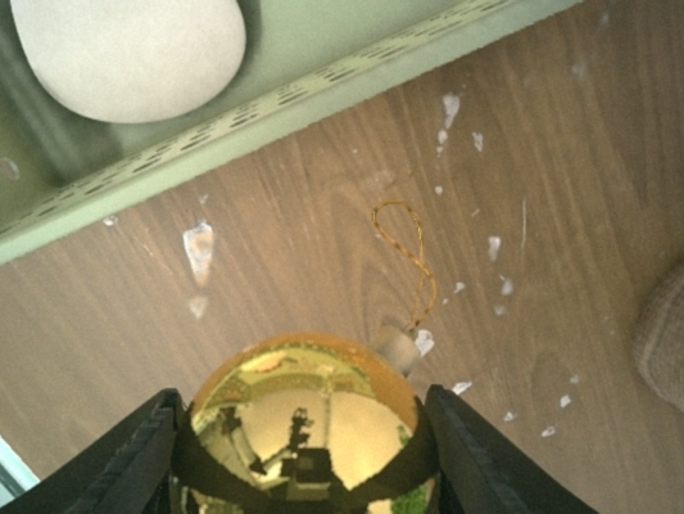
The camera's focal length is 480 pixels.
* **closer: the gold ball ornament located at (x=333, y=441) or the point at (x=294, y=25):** gold ball ornament located at (x=333, y=441)
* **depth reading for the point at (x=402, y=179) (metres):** 0.214
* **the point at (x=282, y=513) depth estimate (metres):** 0.065
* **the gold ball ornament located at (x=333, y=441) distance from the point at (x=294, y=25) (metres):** 0.165
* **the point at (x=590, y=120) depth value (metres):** 0.215
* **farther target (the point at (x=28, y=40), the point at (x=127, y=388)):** point at (x=127, y=388)
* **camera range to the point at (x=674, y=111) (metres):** 0.218
